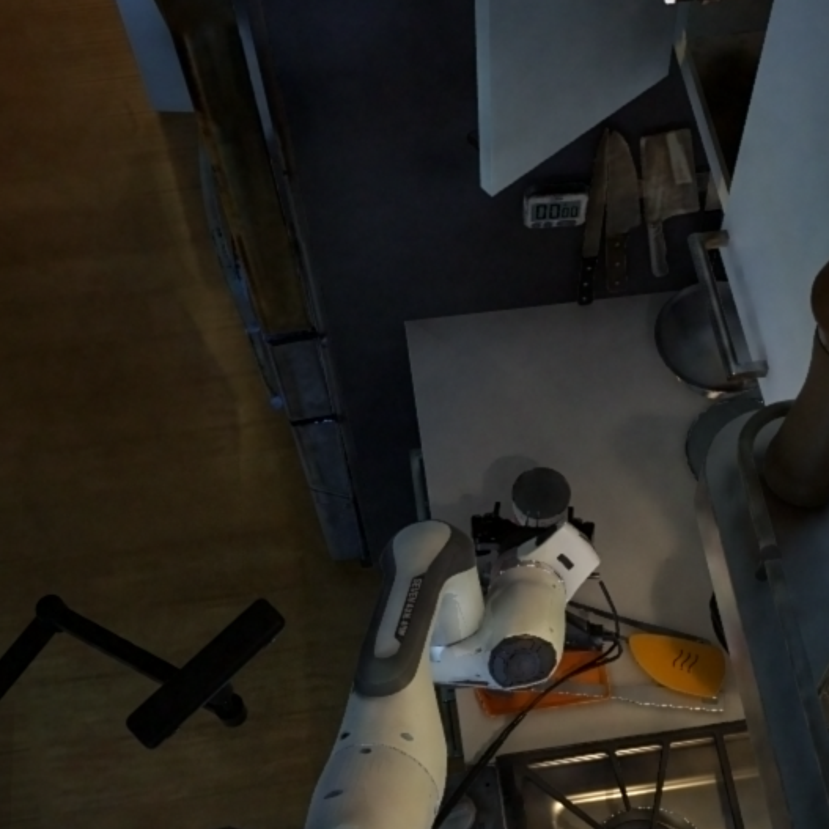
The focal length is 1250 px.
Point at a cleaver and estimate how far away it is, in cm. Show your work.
Location: (674, 189)
Opposite edges: (643, 205), (698, 199)
Apparent span = √((698 − 643)² + (205 − 199)²) = 55 px
Real span ≈ 7.4 cm
Distance from the camera = focal length × real span ÷ apparent span = 1250 × 7.4 ÷ 55 = 168.2 cm
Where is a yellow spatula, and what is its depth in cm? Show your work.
Location: (672, 659)
Opposite edges: (632, 653), (723, 675)
Apparent span = √((723 − 632)² + (675 − 653)²) = 94 px
Real span ≈ 11.5 cm
Distance from the camera = focal length × real span ÷ apparent span = 1250 × 11.5 ÷ 94 = 152.9 cm
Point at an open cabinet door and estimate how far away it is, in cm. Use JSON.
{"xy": [548, 73], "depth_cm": 124.4}
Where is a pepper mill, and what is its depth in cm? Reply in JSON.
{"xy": [817, 417], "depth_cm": 72.9}
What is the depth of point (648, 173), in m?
1.62
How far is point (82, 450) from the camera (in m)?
2.81
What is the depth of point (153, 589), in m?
2.64
